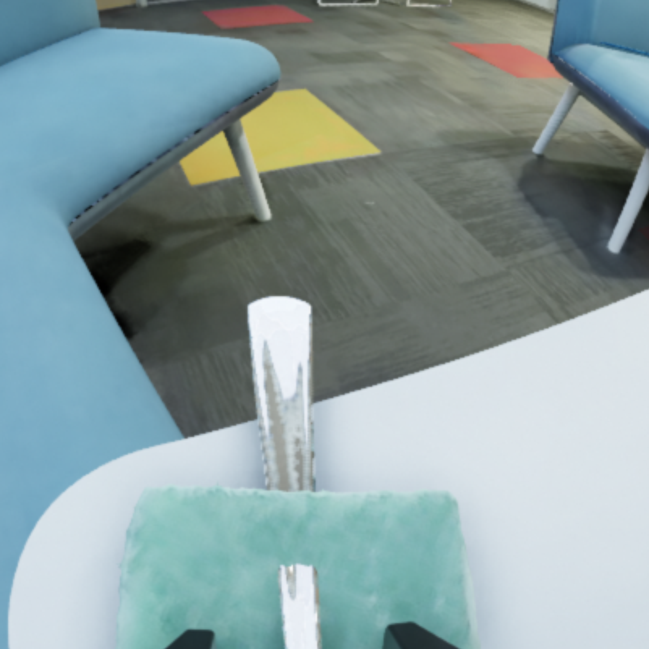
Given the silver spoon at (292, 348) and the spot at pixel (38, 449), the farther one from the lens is the spot at pixel (38, 449).
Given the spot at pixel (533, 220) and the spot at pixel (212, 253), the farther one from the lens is the spot at pixel (533, 220).
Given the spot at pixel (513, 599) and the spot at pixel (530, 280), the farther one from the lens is the spot at pixel (530, 280).
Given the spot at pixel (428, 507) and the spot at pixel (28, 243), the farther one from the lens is the spot at pixel (28, 243).
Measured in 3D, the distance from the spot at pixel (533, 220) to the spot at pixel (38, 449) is 1364 millimeters.
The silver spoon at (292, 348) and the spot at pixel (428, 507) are 54 millimeters apart.
